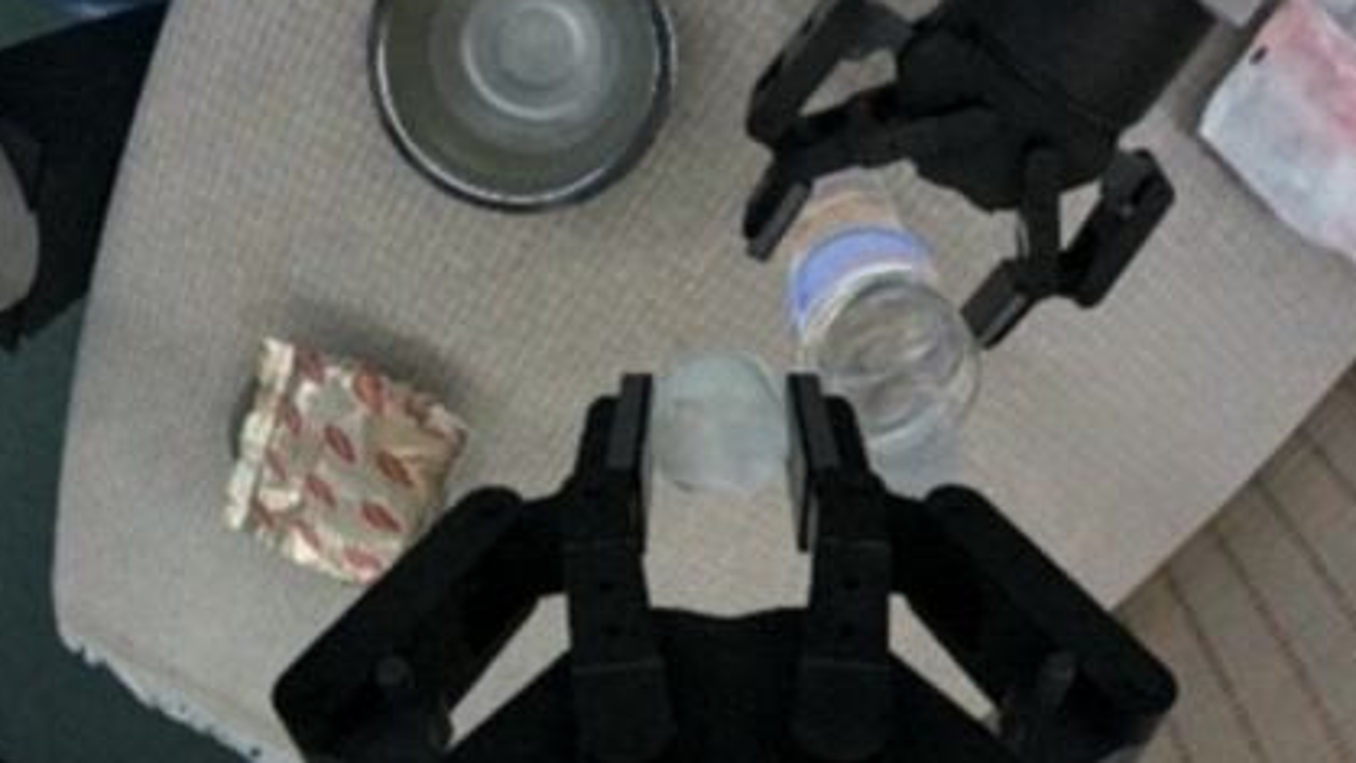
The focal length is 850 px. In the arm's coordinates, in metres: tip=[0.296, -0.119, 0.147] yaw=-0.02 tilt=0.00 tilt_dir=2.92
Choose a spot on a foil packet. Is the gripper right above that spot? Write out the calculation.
Foil packet: pixel (381, 459)
Spot straight below the gripper: (713, 136)
Error right in the image ≈ -0.171 m
Error up in the image ≈ -0.147 m
Image right, in the arm's axes = (cos(yaw), sin(yaw)) = (cos(-0.02), sin(-0.02)) = (1.000, -0.020)
Image up, in the arm's axes = (-sin(yaw), cos(yaw)) = (0.020, 1.000)
Move = error right * image right + error up * image up = -0.171 * (1.000, -0.020) + (-0.147) * (0.020, 1.000) = (-0.174, -0.144) m
Goal = tip + move = (0.296, -0.119) + (-0.174, -0.144) = (0.122, -0.263) m
Length of the move = sqrt((-0.174)^2 + (-0.144)^2) = 0.226 m
Lined up (within 0.02 m)? 0.226 >= 0.02, so no
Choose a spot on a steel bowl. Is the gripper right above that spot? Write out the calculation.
Steel bowl: pixel (553, 99)
Spot straight below the gripper: (713, 136)
Error right in the image ≈ -0.076 m
Error up in the image ≈ 0.019 m
Image right, in the arm's axes = (cos(yaw), sin(yaw)) = (cos(-0.02), sin(-0.02)) = (1.000, -0.020)
Image up, in the arm's axes = (-sin(yaw), cos(yaw)) = (0.020, 1.000)
Move = error right * image right + error up * image up = -0.076 * (1.000, -0.020) + 0.019 * (0.020, 1.000) = (-0.076, 0.021) m
Goal = tip + move = (0.296, -0.119) + (-0.076, 0.021) = (0.220, -0.098) m
Length of the move = sqrt((-0.076)^2 + 0.021^2) = 0.079 m
Lined up (within 0.02 m)? 0.079 >= 0.02, so no
